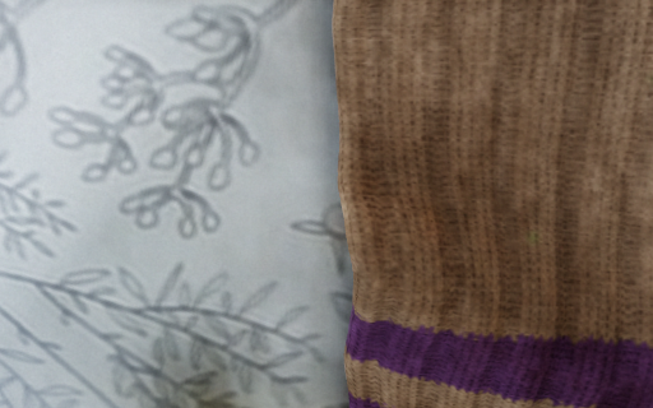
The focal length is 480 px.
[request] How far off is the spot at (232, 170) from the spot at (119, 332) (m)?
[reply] 0.04 m.
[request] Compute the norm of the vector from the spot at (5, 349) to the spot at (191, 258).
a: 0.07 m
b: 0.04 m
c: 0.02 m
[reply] b
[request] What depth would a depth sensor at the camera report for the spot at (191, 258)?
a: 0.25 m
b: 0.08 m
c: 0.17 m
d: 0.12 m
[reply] b
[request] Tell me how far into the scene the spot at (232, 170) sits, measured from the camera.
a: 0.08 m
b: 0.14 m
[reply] a
